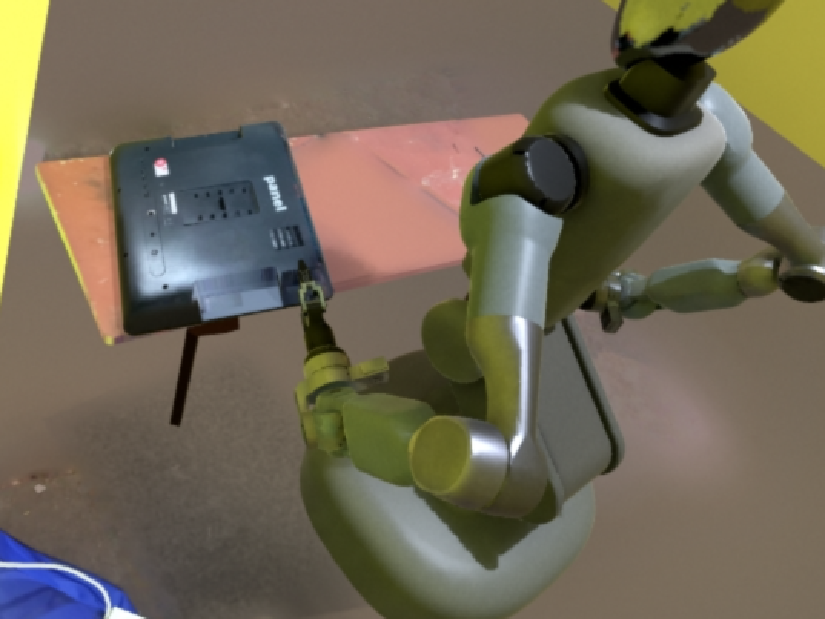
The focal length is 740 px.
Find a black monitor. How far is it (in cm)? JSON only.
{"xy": [232, 244], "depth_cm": 128.1}
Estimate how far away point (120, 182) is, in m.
1.378
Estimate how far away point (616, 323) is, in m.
1.478
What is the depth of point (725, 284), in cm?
134.5
